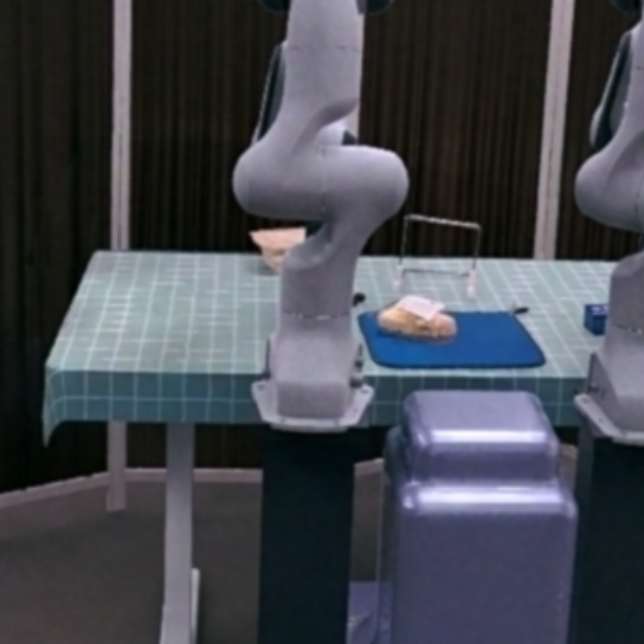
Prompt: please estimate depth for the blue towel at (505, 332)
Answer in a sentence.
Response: I'd say 2.63 meters.

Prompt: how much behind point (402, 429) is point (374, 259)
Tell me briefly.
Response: Around 0.82 meters deeper.

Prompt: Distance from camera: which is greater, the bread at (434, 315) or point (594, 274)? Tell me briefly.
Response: Point (594, 274), by depth.

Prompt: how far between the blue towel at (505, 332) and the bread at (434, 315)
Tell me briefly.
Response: Around 0.15 meters, point to point.

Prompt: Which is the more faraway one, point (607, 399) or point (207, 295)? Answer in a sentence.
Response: Point (207, 295) sits farther back.

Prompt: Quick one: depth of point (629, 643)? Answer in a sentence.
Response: I'd say 2.33 meters.

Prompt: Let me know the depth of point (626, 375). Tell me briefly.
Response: 2.16 meters or so.

